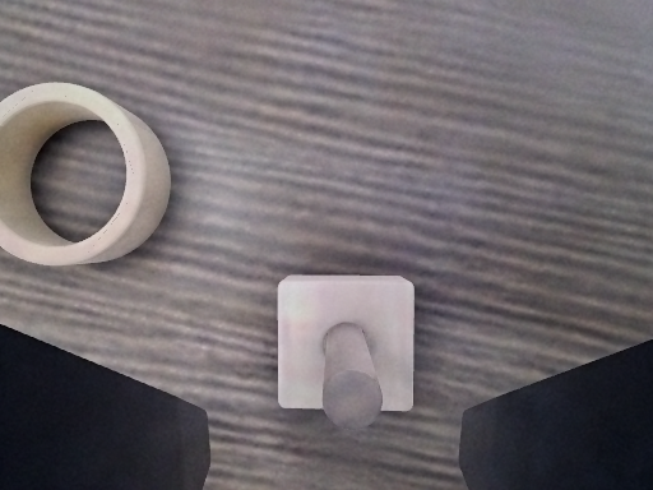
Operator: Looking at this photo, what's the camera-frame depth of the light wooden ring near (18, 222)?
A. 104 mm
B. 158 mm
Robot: A.
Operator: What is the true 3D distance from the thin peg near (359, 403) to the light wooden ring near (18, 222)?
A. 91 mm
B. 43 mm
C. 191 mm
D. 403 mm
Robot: A.
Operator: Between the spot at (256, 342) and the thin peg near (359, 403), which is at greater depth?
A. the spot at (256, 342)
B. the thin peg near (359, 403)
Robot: A.
